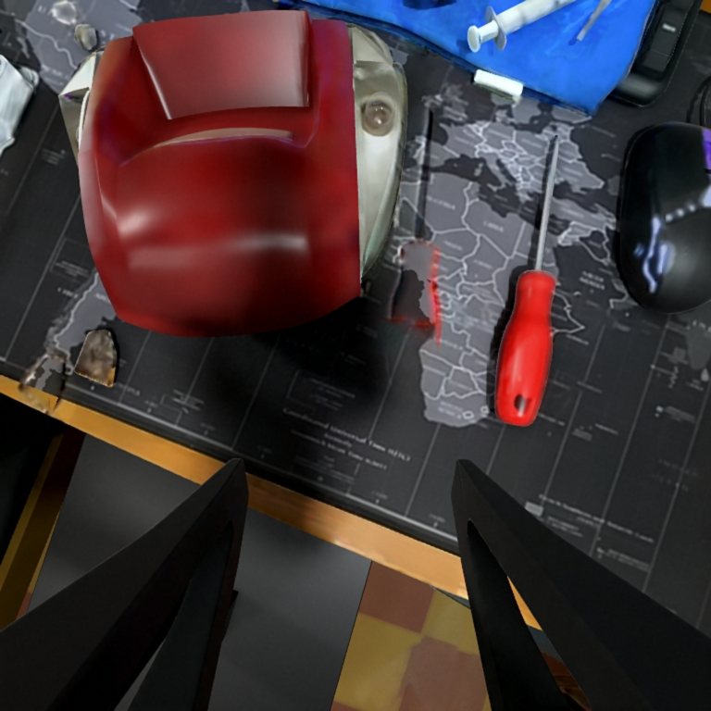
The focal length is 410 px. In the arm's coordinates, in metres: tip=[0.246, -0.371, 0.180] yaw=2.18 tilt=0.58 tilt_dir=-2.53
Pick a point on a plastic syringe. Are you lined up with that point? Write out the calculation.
Plastic syringe: at (494, 22)
Going straight down, the gripper lands at: (349, 421)
Offset right in the picture ≈ 0.083 m
Offset up in the picture ≈ 0.232 m
Picture right, in the arm's axes = (cos(yaw), sin(yaw)) = (cos(2.18), sin(2.18)) = (-0.572, 0.820)
Picture up, in the arm's axes = (-sin(yaw), cos(yaw)) = (-0.820, -0.572)
Move = offset right × picture right + offset up × picture up = 0.083 × (-0.572, 0.820) + 0.232 × (-0.820, -0.572) = (-0.238, -0.065) m
Target = tip + move = (0.246, -0.371) + (-0.238, -0.065) = (0.008, -0.436) m
Distance to move = √((-0.238)² + (-0.065)²) = 0.247 m
Lined up (within 0.02 m)? 0.247 ≥ 0.02, so no
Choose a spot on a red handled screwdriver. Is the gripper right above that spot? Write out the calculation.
Red handled screwdriver: at (517, 355)
Going straight down, the gripper lands at: (349, 421)
Offset right in the picture ≈ 0.097 m
Offset up in the picture ≈ 0.042 m
Picture right, in the arm's axes = (cos(yaw), sin(yaw)) = (cos(2.18), sin(2.18)) = (-0.572, 0.820)
Picture up, in the arm's axes = (-sin(yaw), cos(yaw)) = (-0.820, -0.572)
Move = offset right × picture right + offset up × picture up = 0.097 × (-0.572, 0.820) + 0.042 × (-0.820, -0.572) = (-0.090, 0.056) m
Target = tip + move = (0.246, -0.371) + (-0.090, 0.056) = (0.156, -0.315) m
Distance to move = √((-0.090)² + 0.056²) = 0.106 m
Lined up (within 0.02 m)? 0.106 ≥ 0.02, so no
